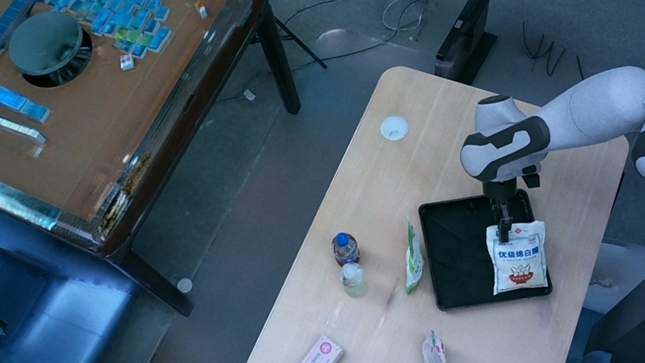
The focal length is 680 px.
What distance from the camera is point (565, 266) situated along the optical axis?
166.9 cm

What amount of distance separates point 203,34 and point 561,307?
1.267 metres

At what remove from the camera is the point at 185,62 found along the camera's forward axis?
79.71 inches

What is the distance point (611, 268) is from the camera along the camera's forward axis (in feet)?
7.318

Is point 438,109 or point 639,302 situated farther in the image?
point 438,109

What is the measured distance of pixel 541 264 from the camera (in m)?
1.580

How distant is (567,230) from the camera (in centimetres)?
170.6

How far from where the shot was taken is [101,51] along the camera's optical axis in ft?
6.824

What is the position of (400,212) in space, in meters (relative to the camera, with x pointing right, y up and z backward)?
(0.203, -0.080, -1.779)

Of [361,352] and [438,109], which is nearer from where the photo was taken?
[361,352]

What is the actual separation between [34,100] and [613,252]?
1900 mm

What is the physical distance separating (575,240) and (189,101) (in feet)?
3.626

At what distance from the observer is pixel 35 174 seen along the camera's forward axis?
1928mm

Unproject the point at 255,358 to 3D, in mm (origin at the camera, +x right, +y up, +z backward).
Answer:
(-165, -434, -1669)

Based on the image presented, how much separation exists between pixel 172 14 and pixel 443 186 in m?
0.993

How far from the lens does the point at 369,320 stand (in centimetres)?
167.3

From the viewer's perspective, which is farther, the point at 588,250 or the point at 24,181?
the point at 24,181
